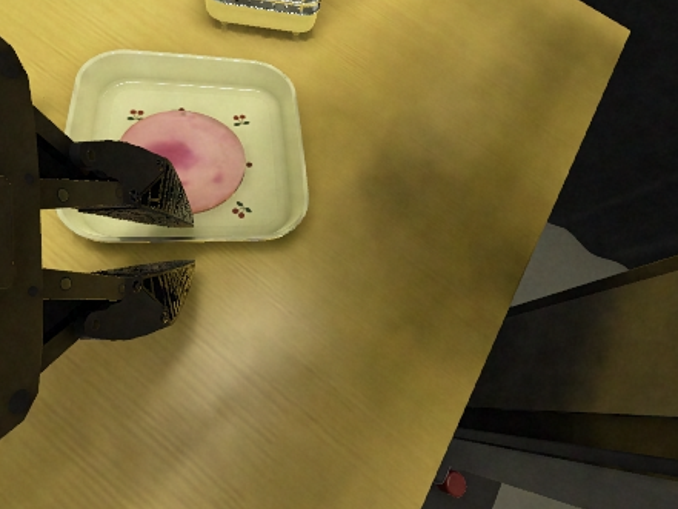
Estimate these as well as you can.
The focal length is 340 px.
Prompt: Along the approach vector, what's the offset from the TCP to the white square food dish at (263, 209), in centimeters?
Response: 4.4 cm ahead.

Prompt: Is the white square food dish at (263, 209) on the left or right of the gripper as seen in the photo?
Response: Looks like right.

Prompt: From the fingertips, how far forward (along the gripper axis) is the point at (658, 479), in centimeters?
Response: Looks like 0.6 cm.

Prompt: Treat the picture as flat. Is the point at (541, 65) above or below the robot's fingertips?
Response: The point at (541, 65) appears above the robot's fingertips in the picture.

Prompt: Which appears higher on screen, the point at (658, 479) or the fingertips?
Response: The fingertips are higher in the photo.

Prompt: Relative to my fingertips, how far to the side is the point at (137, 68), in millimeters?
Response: It comes to 62 mm to the left.

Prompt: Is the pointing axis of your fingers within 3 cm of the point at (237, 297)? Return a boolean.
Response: False

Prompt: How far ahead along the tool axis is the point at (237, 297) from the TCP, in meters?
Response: Estimated 0.017 m.

